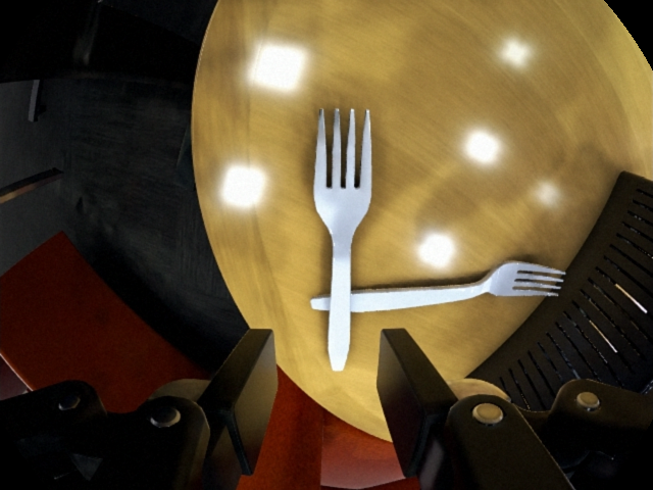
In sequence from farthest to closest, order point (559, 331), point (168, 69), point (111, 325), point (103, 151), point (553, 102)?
point (103, 151), point (111, 325), point (168, 69), point (559, 331), point (553, 102)

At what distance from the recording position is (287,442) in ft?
1.224

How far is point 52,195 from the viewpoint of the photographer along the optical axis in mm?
670

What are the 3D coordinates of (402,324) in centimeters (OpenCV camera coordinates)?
(4.8, 5.0, 15.1)

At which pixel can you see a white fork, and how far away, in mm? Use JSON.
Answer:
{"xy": [352, 204], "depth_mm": 114}

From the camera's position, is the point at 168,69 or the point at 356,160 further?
the point at 168,69

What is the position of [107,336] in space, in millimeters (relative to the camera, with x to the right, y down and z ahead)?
(-661, 276, 535)

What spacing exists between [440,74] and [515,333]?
189 mm

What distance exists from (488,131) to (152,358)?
92.9 centimetres

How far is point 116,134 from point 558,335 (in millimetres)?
1063

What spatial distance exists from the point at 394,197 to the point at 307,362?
12.8 centimetres

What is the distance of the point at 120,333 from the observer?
58.2 centimetres

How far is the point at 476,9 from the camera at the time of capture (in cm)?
7.0

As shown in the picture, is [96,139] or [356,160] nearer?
[356,160]

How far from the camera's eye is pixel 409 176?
0.365ft

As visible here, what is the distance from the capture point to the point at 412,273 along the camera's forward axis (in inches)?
5.28

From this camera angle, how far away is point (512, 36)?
74 millimetres

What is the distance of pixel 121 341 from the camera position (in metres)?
0.569
